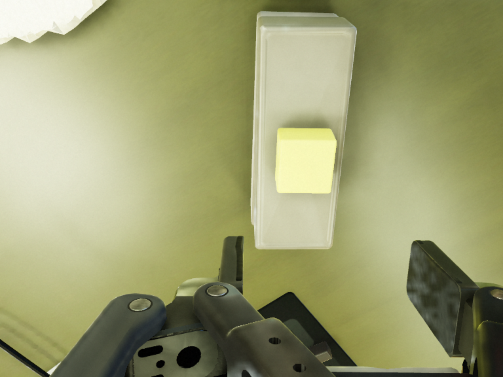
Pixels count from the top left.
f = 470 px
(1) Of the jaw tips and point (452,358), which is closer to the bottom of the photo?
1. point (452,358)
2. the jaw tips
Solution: 1
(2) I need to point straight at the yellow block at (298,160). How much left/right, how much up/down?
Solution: left 1 mm, up 19 mm
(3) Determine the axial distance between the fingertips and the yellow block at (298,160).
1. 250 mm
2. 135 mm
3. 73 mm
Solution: 3
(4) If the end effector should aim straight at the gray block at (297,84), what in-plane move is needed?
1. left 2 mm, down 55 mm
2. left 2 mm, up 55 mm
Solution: 2
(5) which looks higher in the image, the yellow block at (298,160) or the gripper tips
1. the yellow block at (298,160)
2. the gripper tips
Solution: 1
